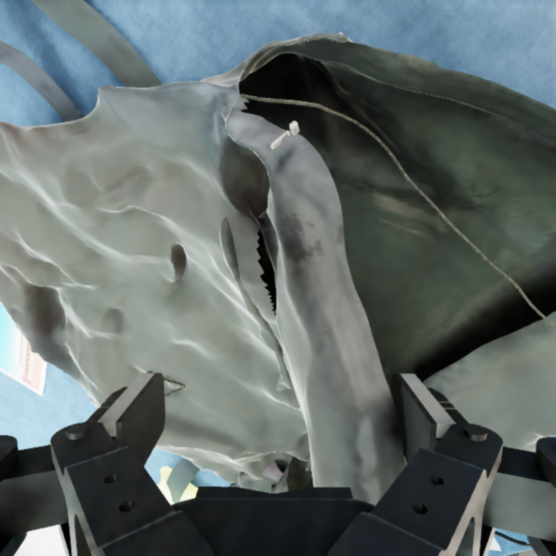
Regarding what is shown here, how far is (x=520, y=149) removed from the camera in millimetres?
172

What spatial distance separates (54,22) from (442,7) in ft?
0.740

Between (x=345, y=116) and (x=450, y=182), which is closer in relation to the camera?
(x=345, y=116)

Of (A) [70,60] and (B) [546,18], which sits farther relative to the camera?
(A) [70,60]

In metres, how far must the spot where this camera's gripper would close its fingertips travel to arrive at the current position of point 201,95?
0.114

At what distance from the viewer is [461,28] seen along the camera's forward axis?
0.193 metres

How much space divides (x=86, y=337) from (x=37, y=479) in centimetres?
26.5

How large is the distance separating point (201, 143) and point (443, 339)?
194 millimetres

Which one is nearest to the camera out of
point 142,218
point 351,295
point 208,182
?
point 351,295

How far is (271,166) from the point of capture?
13.3cm

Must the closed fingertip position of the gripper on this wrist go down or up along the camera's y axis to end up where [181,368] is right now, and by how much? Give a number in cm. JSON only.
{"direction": "down", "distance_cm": 3.0}

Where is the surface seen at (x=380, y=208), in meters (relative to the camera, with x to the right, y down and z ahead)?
(0.056, -0.038, 0.221)

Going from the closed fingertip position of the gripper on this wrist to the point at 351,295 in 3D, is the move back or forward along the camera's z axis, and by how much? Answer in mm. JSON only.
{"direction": "back", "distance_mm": 22}

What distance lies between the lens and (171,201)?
0.193 m

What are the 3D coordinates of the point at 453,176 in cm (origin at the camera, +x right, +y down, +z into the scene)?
(8.2, -4.7, 18.9)

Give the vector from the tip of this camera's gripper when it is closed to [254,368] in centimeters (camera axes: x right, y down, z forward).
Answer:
(-1.6, 2.0, 13.2)

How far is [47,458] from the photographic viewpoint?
0.098m

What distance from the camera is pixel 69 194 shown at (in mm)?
199

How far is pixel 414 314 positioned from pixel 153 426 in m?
0.176

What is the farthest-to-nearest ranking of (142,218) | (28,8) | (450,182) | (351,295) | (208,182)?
1. (28,8)
2. (142,218)
3. (450,182)
4. (208,182)
5. (351,295)

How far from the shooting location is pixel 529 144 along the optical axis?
16.8cm

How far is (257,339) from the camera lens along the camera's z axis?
248 mm

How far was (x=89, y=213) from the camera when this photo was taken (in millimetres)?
216

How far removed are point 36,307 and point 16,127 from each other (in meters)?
0.172

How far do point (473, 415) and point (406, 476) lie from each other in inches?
8.02

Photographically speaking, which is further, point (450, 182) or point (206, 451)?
point (206, 451)

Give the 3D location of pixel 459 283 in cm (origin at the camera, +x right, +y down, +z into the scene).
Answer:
(10.3, 0.3, 22.9)
